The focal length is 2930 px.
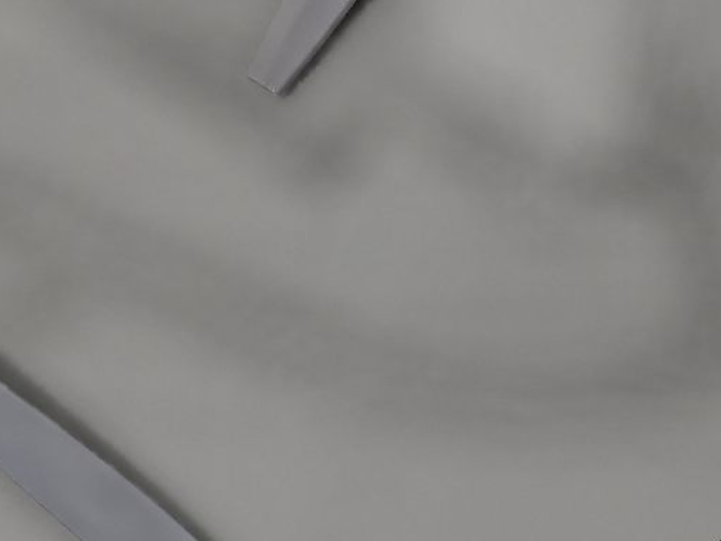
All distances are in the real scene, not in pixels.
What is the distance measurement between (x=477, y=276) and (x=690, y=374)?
0.039m

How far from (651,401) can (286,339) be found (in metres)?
0.061

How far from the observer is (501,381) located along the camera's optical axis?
1.511ft

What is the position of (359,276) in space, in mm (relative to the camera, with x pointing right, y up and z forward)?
(0, -1, 473)

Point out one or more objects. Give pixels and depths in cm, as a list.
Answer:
- utensil [41, 464]: 47.3 cm

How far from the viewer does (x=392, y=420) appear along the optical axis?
1.522 ft

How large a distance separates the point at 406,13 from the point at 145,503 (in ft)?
0.300

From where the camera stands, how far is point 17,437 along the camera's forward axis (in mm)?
475

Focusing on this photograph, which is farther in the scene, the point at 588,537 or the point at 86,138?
the point at 86,138

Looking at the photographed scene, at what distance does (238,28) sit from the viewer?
0.492 meters

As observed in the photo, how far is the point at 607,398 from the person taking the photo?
0.454m

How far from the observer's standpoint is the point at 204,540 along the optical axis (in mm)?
468

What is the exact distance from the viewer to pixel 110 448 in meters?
0.477

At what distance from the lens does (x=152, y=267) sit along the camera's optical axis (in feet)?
1.588

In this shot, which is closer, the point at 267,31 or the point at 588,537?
the point at 588,537

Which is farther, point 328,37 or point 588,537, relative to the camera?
point 328,37

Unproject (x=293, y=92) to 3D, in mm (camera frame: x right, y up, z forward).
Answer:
(-11, 30, 486)
